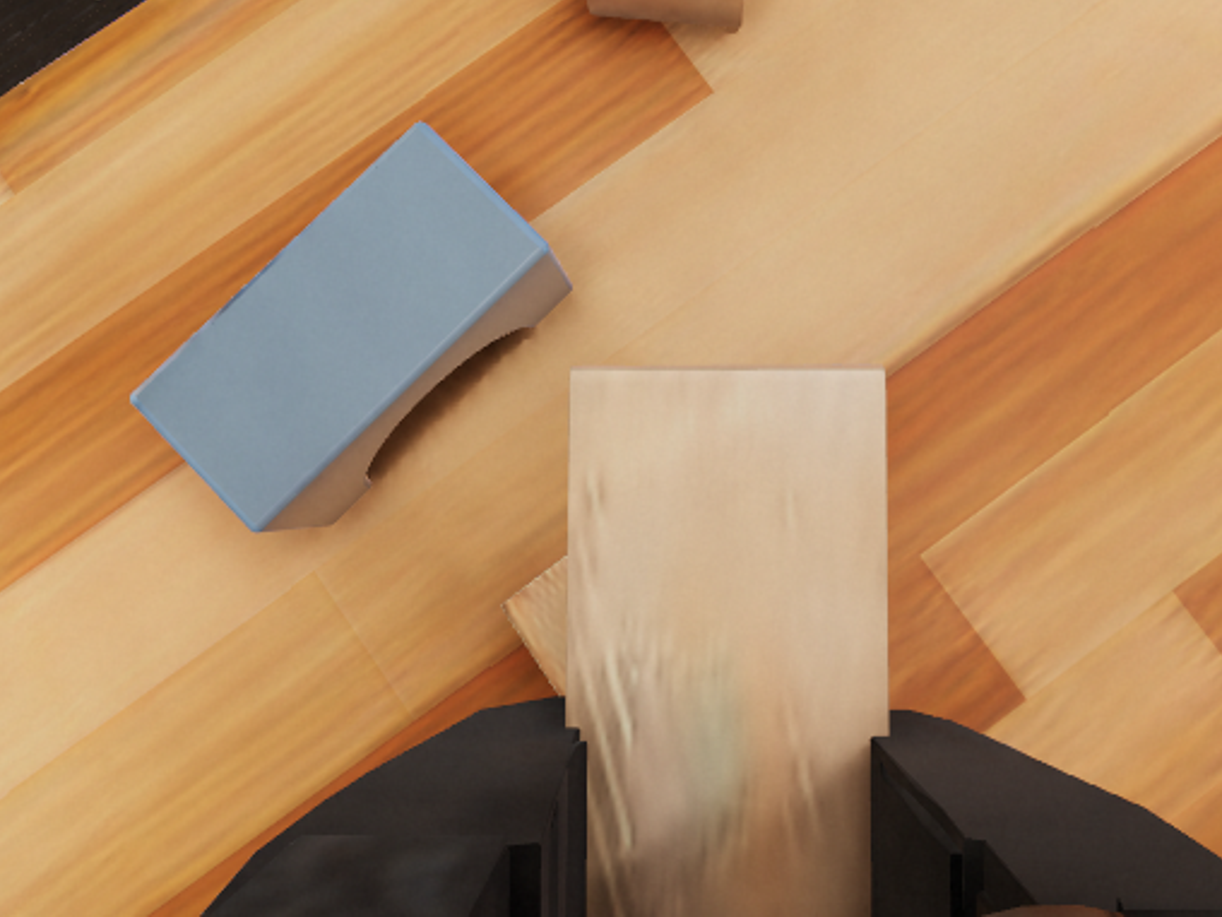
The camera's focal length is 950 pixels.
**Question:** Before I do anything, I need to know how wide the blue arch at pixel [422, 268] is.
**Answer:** 30 millimetres

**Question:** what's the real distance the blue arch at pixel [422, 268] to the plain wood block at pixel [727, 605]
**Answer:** 82 millimetres

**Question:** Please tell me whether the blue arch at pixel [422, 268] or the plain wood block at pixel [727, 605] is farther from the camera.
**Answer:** the blue arch

